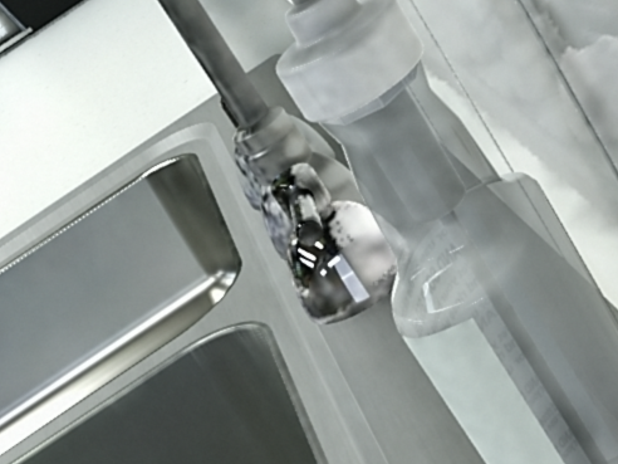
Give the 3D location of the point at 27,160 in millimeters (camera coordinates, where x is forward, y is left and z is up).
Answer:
(1457, 260, 66)

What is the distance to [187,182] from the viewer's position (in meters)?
1.18

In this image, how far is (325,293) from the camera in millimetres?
717

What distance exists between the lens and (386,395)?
0.63 meters

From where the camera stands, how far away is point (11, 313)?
1198 millimetres

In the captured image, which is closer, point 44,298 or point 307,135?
point 307,135

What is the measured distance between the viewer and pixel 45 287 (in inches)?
47.11

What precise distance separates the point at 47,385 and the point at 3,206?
0.671 feet

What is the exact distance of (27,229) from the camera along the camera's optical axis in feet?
3.97

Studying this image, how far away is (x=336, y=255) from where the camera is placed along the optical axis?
71.2cm

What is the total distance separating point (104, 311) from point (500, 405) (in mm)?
832

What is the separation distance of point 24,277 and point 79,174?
0.426ft

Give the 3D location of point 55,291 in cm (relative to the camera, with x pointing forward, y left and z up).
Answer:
(119.8, 19.2, -4.5)

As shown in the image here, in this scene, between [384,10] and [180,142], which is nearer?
[384,10]

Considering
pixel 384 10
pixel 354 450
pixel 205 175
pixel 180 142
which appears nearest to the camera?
pixel 384 10

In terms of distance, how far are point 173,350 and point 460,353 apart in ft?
1.50

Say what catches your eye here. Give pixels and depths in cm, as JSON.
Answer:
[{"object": "clear soap pump bottle", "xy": [511, 269], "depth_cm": 38.7}]

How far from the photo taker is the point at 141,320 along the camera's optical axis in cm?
121.1
